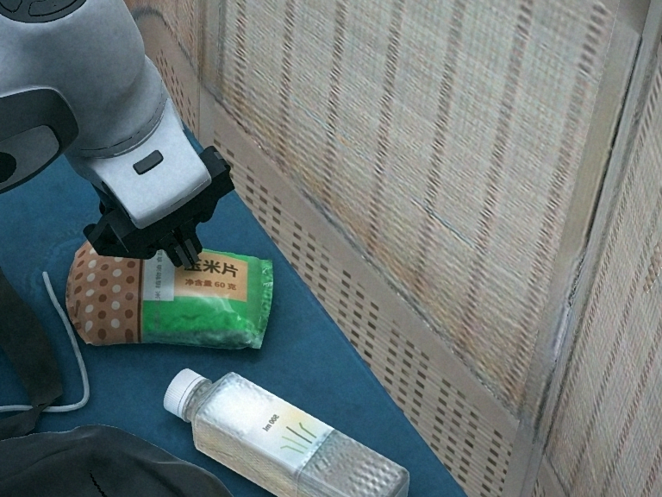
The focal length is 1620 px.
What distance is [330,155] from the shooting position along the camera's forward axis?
1.639 meters

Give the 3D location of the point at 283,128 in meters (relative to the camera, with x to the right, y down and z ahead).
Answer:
(-0.049, -0.124, 1.673)

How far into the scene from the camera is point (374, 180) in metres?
1.609

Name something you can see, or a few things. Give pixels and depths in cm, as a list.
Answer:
- plastic bottle (229, 405): 124.6 cm
- white cord (73, 339): 134.2 cm

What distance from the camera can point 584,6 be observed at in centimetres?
127.9

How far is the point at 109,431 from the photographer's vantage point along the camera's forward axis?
49.74 inches

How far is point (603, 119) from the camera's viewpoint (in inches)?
52.26

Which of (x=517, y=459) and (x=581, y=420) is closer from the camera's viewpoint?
(x=581, y=420)

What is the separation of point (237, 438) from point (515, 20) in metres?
0.417

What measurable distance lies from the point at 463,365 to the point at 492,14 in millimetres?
446

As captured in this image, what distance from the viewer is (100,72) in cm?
106.9

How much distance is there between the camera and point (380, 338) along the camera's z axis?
1756 millimetres

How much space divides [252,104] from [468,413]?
39.6 centimetres

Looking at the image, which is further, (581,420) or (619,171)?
(581,420)

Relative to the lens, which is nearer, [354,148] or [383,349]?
[354,148]

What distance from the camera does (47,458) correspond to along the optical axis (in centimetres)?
122.7

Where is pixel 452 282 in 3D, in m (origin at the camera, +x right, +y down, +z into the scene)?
(0.121, 0.034, 1.608)

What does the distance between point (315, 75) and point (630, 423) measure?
48.1 cm
